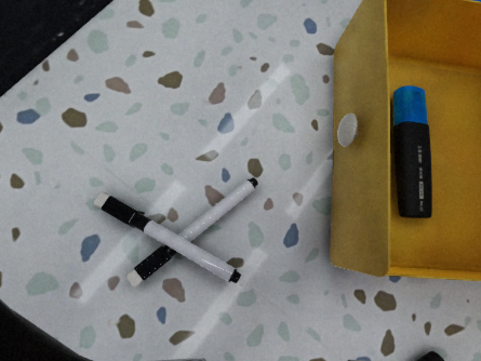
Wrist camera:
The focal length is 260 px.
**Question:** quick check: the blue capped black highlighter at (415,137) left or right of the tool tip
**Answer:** right

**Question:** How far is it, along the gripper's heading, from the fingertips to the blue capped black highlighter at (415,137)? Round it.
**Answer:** around 5 inches

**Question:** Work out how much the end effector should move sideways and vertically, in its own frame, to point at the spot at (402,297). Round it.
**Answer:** right by 4 inches, down by 2 inches

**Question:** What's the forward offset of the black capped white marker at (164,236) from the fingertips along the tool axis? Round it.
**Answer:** around 3 inches

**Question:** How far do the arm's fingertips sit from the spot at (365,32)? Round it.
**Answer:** around 8 inches

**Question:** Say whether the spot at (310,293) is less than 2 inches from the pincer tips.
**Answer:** no

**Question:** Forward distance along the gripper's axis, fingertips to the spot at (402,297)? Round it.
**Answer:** around 4 inches

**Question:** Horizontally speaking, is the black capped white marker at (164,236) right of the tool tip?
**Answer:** no

